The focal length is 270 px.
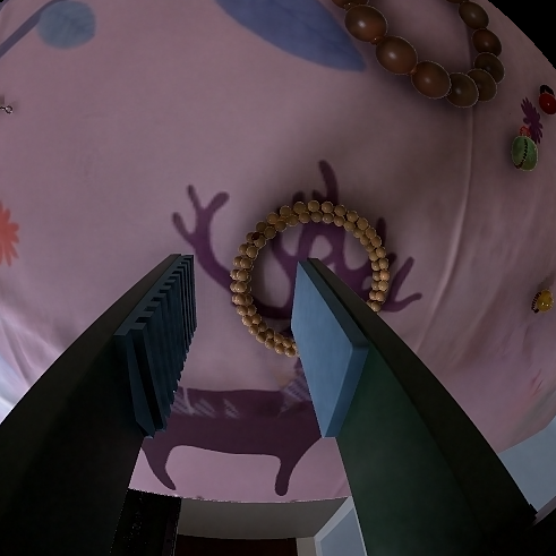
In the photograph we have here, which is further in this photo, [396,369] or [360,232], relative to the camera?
[360,232]

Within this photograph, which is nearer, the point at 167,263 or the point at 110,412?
the point at 110,412

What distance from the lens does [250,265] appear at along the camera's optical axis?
0.096 m

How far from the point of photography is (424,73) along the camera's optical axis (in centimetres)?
7.2

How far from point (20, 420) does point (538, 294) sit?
240mm

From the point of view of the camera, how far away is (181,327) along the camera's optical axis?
0.062 metres

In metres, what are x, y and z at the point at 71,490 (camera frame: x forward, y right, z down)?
(0.016, -0.022, 0.023)

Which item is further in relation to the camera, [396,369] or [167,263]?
[167,263]

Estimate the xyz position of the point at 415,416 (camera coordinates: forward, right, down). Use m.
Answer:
(0.024, 0.016, 0.015)

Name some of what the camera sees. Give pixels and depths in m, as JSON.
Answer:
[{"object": "light tan bead strand", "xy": [324, 213], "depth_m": 0.095}, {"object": "brown wooden bead bracelet", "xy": [392, 58], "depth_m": 0.070}]

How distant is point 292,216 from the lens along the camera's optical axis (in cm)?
9.2

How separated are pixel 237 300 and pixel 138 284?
51mm

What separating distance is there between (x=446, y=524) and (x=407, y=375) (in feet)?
0.062

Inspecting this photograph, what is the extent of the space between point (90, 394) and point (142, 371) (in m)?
0.013

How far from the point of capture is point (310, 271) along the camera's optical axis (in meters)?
0.070

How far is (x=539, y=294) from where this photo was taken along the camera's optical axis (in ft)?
0.413

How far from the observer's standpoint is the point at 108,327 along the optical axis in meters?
0.034

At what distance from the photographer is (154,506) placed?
0.324 m
